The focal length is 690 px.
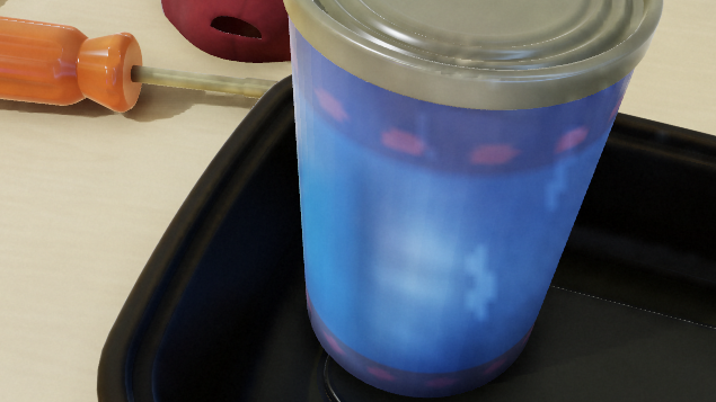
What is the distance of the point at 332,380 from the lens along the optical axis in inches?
7.80

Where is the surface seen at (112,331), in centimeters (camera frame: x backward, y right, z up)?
(-16.0, -5.4, -2.9)

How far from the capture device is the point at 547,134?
0.400ft

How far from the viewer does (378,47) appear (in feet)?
0.371

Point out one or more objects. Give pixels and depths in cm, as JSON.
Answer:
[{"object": "orange screwdriver", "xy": [47, 62], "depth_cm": 25.6}]

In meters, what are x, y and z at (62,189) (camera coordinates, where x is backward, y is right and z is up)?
(-0.250, -0.101, 0.004)

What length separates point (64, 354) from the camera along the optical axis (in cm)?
20.8

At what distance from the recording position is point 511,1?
129 millimetres

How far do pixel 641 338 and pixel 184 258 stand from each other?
138 mm

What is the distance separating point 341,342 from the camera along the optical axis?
0.191 metres

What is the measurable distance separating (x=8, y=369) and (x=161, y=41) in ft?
0.516

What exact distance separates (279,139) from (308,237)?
4.8 cm

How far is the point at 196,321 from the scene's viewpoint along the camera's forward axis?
180 mm

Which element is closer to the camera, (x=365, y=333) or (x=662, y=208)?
(x=365, y=333)

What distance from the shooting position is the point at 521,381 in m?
0.198

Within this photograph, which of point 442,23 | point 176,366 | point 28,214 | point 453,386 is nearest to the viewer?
point 442,23

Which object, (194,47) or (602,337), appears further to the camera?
(194,47)

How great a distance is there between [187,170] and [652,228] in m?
0.165
